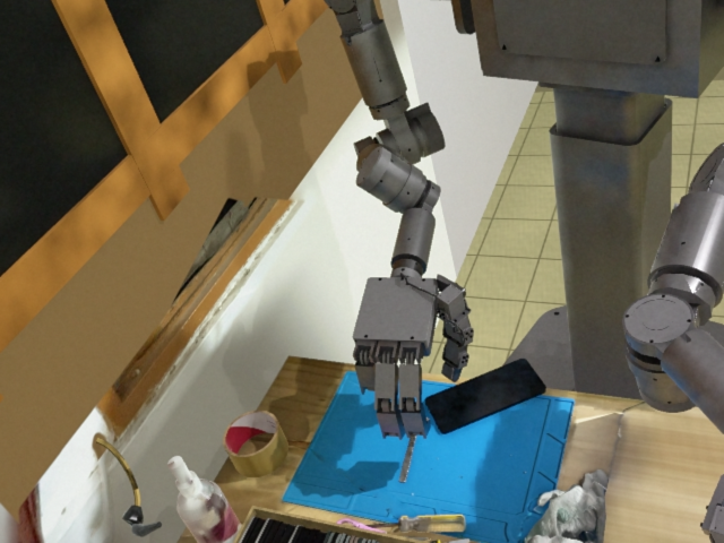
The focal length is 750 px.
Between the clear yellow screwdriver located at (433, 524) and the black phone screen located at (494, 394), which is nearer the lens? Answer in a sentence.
The clear yellow screwdriver sits closer.
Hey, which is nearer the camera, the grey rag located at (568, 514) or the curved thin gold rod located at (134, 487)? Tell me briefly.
the grey rag
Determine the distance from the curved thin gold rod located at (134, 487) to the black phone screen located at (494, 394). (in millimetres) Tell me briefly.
Estimated: 531 millimetres.
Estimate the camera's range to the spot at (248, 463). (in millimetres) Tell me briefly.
Maybe 1041 millimetres.
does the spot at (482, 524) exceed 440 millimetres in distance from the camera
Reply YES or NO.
YES
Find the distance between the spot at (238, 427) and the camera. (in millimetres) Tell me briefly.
Maybe 1096 millimetres.
